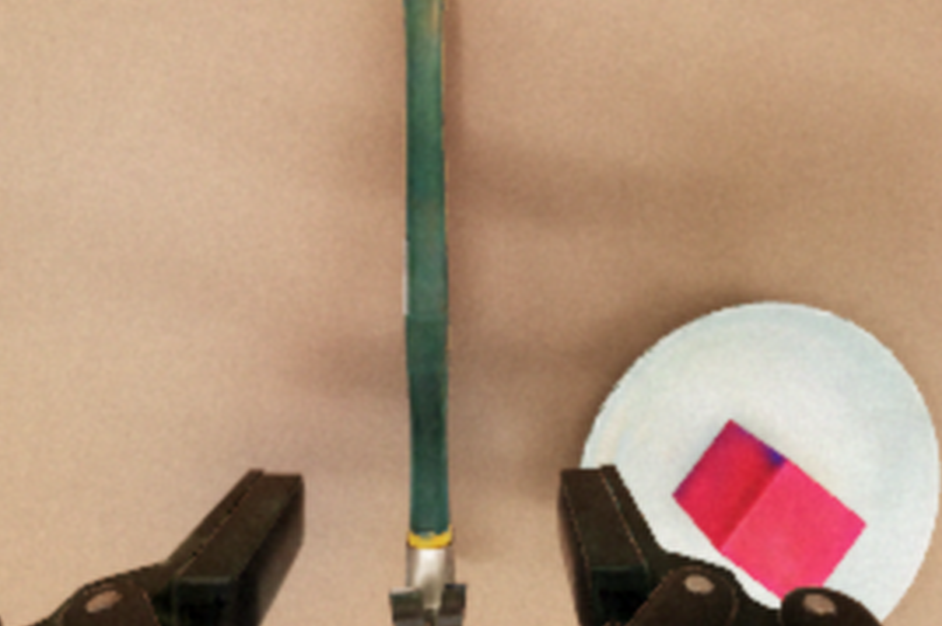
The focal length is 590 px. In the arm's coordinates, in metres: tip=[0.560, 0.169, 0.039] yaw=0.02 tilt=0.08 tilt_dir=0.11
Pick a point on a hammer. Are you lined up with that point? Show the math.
Hammer: pixel (418, 624)
Spot straight below the gripper: (437, 417)
Gap right in the image ≈ -0.007 m
Gap up in the image ≈ -0.053 m
Image right, in the arm's axes = (cos(yaw), sin(yaw)) = (cos(0.02), sin(0.02)) = (1.000, 0.020)
Image up, in the arm's axes = (-sin(yaw), cos(yaw)) = (-0.020, 1.000)
Move = gap right × image right + gap up × image up = -0.007 × (1.000, 0.020) + (-0.053) × (-0.020, 1.000) = (-0.006, -0.053) m
New position = tip + move = (0.560, 0.169) + (-0.006, -0.053) = (0.554, 0.116) m
Distance to move = √((-0.006)² + (-0.053)²) = 0.053 m
Lined up (within 0.02 m)? 0.053 ≥ 0.02, so no
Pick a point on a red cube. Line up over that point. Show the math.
Red cube: pixel (761, 512)
Spot straight below the gripper: (437, 417)
Gap right in the image ≈ 0.133 m
Gap up in the image ≈ -0.048 m
Image right, in the arm's axes = (cos(yaw), sin(yaw)) = (cos(0.02), sin(0.02)) = (1.000, 0.020)
Image up, in the arm's axes = (-sin(yaw), cos(yaw)) = (-0.020, 1.000)
Move = gap right × image right + gap up × image up = 0.133 × (1.000, 0.020) + (-0.048) × (-0.020, 1.000) = (0.134, -0.045) m
New position = tip + move = (0.560, 0.169) + (0.134, -0.045) = (0.694, 0.124) m
Distance to move = √(0.134² + (-0.045)²) = 0.141 m
Lined up already (within 0.02 m)? 0.141 ≥ 0.02, so no
